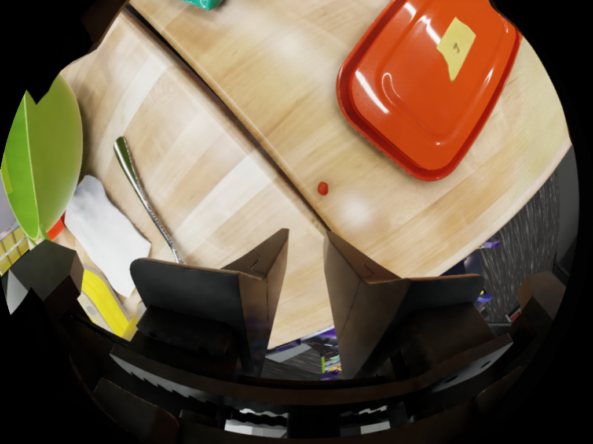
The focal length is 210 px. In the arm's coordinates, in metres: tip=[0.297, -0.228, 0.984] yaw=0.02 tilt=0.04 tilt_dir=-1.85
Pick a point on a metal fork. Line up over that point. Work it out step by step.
Metal fork: pixel (119, 151)
Spot straight below the gripper: (304, 134)
Offset right in the image ≈ -0.175 m
Offset up in the image ≈ 0.043 m (as if seen from straight overhead; perspective puts the point's pixel below the landing spot)
Image right, in the arm's axes = (cos(yaw), sin(yaw)) = (cos(0.02), sin(0.02)) = (1.000, 0.020)
Image up, in the arm's axes = (-sin(yaw), cos(yaw)) = (-0.020, 1.000)
Move = offset right × image right + offset up × image up = -0.175 × (1.000, 0.020) + 0.043 × (-0.020, 1.000) = (-0.176, 0.039) m
New position = tip + move = (0.297, -0.228) + (-0.176, 0.039) = (0.121, -0.189) m
Distance to move = √((-0.176)² + 0.039²) = 0.180 m
Lined up before moving (within 0.02 m)? 0.180 ≥ 0.02, so no
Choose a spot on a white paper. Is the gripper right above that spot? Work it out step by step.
White paper: pixel (117, 249)
Spot straight below the gripper: (304, 134)
Offset right in the image ≈ -0.225 m
Offset up in the image ≈ -0.075 m
Image right, in the arm's axes = (cos(yaw), sin(yaw)) = (cos(0.02), sin(0.02)) = (1.000, 0.020)
Image up, in the arm's axes = (-sin(yaw), cos(yaw)) = (-0.020, 1.000)
Move = offset right × image right + offset up × image up = -0.225 × (1.000, 0.020) + (-0.075) × (-0.020, 1.000) = (-0.224, -0.080) m
New position = tip + move = (0.297, -0.228) + (-0.224, -0.080) = (0.073, -0.308) m
Distance to move = √((-0.224)² + (-0.080)²) = 0.238 m
Lined up (within 0.02 m)? 0.238 ≥ 0.02, so no
